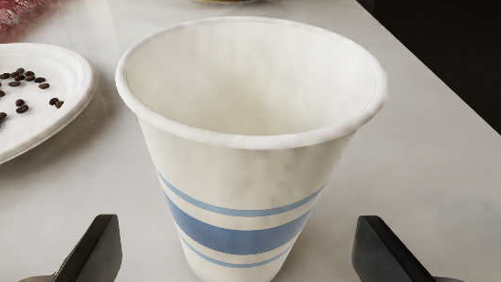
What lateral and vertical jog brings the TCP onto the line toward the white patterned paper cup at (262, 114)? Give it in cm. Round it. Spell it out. two centimetres right, then three centimetres up
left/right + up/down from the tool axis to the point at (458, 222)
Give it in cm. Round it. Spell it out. fourteen centimetres right, then four centimetres down
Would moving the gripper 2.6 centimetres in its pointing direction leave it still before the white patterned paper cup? yes
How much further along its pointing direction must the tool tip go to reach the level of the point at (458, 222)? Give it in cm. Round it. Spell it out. six centimetres
